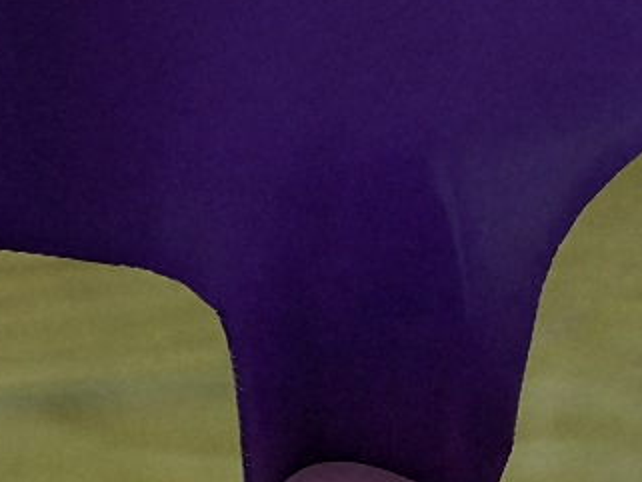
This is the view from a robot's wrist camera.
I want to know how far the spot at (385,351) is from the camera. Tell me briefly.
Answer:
From the viewpoint of this photo, the spot at (385,351) is 0.076 m away.
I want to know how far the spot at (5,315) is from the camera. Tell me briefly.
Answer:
From the viewpoint of this photo, the spot at (5,315) is 0.233 m away.
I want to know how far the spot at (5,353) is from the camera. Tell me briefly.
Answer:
From the viewpoint of this photo, the spot at (5,353) is 0.237 m away.
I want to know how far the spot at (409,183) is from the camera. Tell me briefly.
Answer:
From the viewpoint of this photo, the spot at (409,183) is 0.069 m away.
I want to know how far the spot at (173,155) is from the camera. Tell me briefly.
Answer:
From the viewpoint of this photo, the spot at (173,155) is 0.063 m away.
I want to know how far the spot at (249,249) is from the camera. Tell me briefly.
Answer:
From the viewpoint of this photo, the spot at (249,249) is 0.068 m away.
